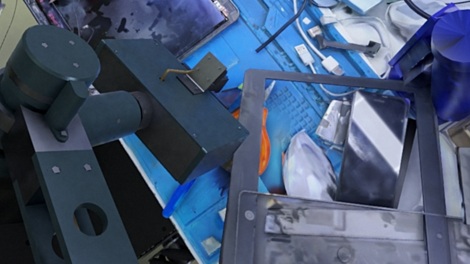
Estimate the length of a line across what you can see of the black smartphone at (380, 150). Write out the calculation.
Real span ~ 6.6 cm
Edges: (344, 145), (402, 154)
Apparent span = sqrt((402 - 344)**2 + (154 - 145)**2) = 59 px
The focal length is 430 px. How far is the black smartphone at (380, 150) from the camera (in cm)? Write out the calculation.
Distance from the camera = focal length * real span / apparent span = 430 * 6.6 / 59 = 48.1 cm
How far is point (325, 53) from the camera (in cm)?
56.8
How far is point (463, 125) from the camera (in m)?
0.460
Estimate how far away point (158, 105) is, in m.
0.379
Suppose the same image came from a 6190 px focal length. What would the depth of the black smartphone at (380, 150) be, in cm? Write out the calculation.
Distance from the camera = focal length * real span / apparent span = 6190 * 6.6 / 59 = 692.4 cm
